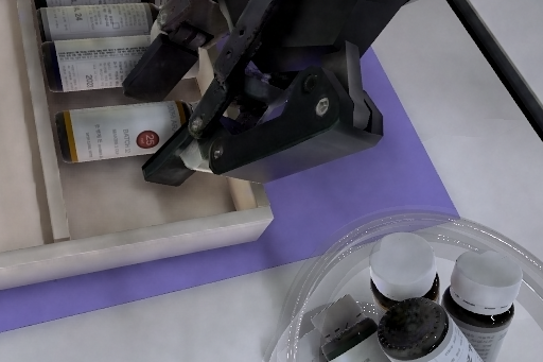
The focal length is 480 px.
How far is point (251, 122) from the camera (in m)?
0.198
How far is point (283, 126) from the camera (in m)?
0.156
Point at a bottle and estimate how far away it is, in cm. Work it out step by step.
Position in the image: (80, 138)
Edge pixels: (122, 105), (128, 155)
Span in the image = sqrt((128 - 122)**2 + (155 - 105)**2) = 50 px
Physical span ~ 2.4 cm
Depth = focal length * physical span / span in the image = 480 * 2.4 / 50 = 23.0 cm
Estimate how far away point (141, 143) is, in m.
0.226
